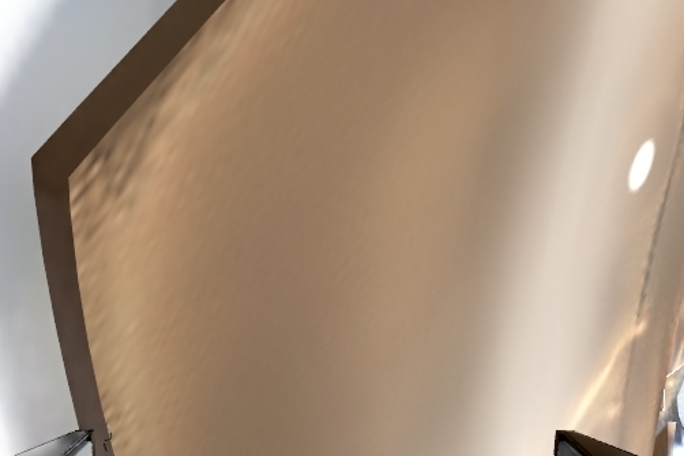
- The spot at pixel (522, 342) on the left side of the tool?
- No
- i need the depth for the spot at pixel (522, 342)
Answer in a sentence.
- I'd say 0.341 metres.
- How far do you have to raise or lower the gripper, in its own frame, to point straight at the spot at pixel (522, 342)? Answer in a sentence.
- The gripper should go 0.073 metres down.
